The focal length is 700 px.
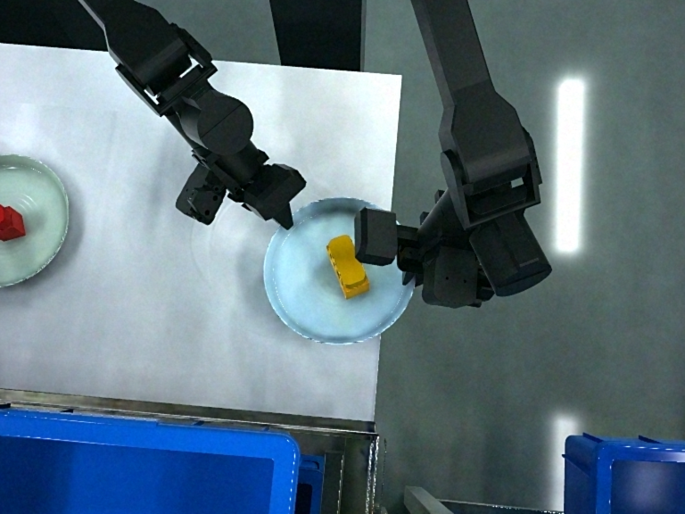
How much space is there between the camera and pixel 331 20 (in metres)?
1.094

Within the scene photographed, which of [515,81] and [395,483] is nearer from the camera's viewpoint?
[395,483]

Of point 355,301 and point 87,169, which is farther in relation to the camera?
point 87,169

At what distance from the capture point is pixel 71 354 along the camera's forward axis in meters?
0.882

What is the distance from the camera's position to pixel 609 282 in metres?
1.669

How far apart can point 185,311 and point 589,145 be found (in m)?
1.240

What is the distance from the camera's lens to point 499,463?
156.6cm

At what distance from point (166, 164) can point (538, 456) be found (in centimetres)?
108.0

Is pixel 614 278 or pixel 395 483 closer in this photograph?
pixel 395 483

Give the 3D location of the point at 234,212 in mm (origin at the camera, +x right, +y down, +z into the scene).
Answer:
(-144, -59, 931)

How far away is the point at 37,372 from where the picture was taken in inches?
34.49

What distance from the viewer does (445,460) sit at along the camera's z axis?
1569 mm

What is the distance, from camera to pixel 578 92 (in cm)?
179.7

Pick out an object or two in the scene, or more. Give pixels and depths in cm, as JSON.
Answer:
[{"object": "yellow block", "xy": [345, 272], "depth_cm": 79.9}]

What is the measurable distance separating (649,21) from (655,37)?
0.151 ft

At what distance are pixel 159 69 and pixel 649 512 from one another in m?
0.775

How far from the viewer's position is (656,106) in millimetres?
1784

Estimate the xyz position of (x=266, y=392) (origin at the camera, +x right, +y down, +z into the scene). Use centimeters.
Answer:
(-9.4, 16.7, 86.7)
